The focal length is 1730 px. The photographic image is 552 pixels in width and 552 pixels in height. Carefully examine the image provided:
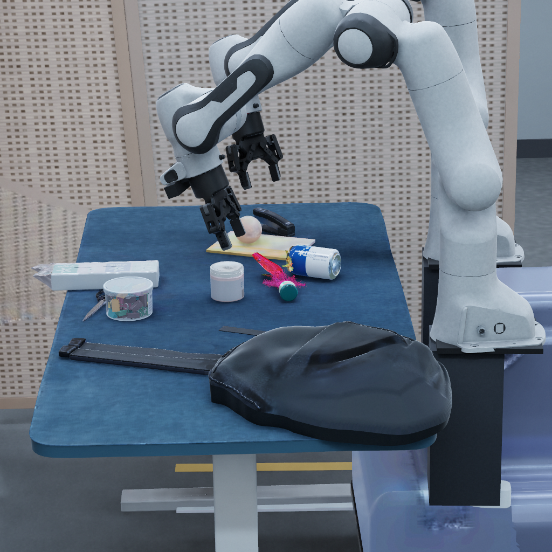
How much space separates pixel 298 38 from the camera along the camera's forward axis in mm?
3239

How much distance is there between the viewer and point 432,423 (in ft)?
9.679

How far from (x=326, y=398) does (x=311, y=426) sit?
0.068 metres

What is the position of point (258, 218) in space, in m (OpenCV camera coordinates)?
(-0.041, -0.136, 4.064)

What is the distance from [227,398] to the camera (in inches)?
121.15

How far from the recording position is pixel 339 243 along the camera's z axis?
156.15 inches

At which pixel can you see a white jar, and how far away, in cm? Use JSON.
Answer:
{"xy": [231, 294], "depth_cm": 359.7}

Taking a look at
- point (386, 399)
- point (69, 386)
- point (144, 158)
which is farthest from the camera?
point (144, 158)

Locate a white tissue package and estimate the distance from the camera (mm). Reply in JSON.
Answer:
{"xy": [78, 277], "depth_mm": 3680}

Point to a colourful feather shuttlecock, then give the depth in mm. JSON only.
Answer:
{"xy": [288, 290], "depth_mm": 3590}

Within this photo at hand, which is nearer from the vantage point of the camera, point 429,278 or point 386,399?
point 386,399

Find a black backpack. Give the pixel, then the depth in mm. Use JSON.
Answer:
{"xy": [398, 372], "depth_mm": 3043}

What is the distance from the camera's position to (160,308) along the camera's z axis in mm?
3575

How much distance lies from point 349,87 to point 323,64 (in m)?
0.095

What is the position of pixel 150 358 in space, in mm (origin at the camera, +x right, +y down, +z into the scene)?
(-239, 157, 3282)

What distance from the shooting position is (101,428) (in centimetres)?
300.7

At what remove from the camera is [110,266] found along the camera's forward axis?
146.26 inches

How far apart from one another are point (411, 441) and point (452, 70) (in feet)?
2.333

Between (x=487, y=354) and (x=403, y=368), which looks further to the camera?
(x=487, y=354)

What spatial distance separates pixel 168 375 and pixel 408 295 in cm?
161.4

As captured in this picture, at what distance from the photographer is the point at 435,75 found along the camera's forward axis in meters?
3.168
